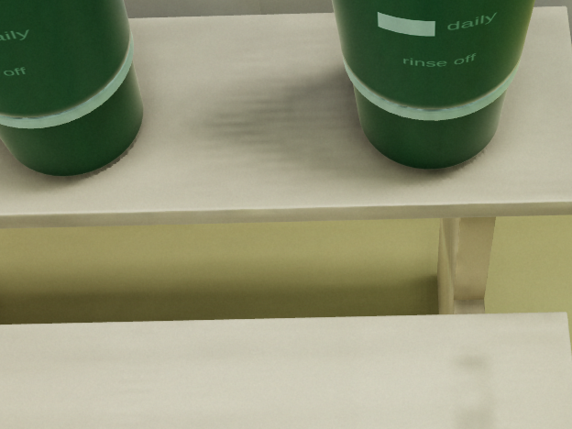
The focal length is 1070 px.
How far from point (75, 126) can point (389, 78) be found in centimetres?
5.9

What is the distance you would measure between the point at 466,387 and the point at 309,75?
7.4cm

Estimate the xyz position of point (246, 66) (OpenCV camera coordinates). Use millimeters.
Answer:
(-8, -31, 226)

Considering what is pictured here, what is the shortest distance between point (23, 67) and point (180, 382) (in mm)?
82

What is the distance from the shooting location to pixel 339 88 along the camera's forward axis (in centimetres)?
22.1

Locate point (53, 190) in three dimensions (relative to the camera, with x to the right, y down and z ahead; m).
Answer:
(-0.045, -0.005, 0.214)

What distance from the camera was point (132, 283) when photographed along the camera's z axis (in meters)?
0.338

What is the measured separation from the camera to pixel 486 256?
22.4 centimetres

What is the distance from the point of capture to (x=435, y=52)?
0.174 m

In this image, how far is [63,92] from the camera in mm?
190

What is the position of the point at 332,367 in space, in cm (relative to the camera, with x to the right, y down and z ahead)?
(1.0, 3.3, 23.1)

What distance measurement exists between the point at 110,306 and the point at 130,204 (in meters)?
0.130

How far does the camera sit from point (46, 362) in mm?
239

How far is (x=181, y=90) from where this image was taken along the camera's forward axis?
224mm

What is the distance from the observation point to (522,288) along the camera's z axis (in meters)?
0.323

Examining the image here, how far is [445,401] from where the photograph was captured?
22.4cm
